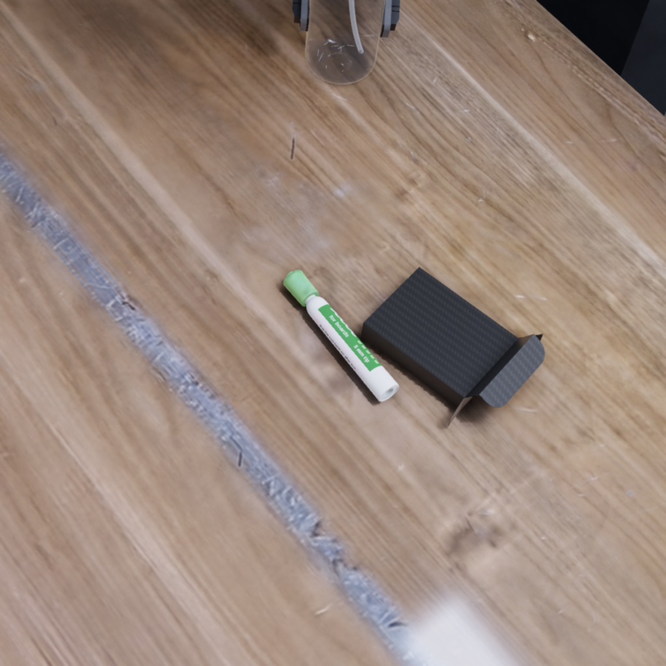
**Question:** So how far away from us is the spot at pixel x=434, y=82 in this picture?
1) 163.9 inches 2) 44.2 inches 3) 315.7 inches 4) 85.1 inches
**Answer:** 2) 44.2 inches

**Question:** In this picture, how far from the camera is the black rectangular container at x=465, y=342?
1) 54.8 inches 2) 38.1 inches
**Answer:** 2) 38.1 inches

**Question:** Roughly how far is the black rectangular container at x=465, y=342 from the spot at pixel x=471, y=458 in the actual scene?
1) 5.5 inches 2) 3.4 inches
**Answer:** 2) 3.4 inches

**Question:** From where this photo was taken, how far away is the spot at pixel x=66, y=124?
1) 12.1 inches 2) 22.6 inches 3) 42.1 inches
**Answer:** 3) 42.1 inches

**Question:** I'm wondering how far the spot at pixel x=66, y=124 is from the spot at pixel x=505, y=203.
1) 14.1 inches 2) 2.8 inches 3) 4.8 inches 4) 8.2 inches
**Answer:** 1) 14.1 inches

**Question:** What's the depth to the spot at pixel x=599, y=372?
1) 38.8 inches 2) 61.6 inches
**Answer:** 1) 38.8 inches

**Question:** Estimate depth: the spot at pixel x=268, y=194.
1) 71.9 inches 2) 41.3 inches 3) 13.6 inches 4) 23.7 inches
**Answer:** 2) 41.3 inches

